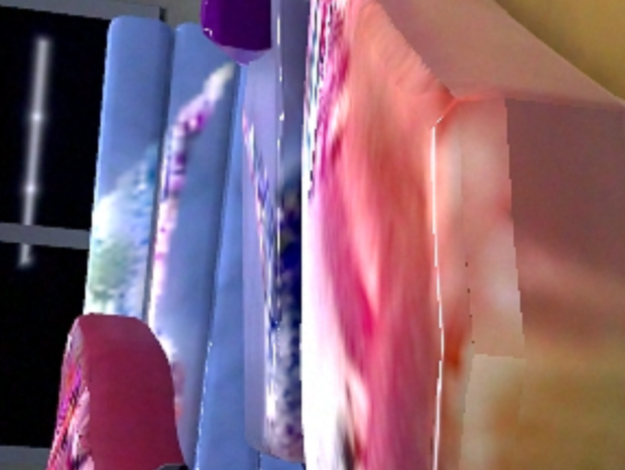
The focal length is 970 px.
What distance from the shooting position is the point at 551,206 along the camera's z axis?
7.8cm

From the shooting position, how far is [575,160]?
80mm

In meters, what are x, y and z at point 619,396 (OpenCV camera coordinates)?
(0.024, 0.013, 0.076)

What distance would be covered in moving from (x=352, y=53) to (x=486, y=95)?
5.1 centimetres

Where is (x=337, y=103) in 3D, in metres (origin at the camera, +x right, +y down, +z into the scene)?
(0.004, -0.019, 0.140)

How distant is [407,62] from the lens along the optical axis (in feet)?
0.322

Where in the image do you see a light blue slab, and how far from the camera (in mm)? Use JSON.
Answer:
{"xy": [134, 66], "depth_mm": 828}

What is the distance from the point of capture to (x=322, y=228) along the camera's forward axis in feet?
0.464

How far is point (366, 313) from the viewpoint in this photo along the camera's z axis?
10.8 centimetres

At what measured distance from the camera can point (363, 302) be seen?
0.359 feet

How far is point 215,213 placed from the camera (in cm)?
86.6

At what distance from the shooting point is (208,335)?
0.892m

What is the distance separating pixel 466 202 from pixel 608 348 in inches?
0.63

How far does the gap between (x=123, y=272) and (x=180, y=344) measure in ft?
0.276
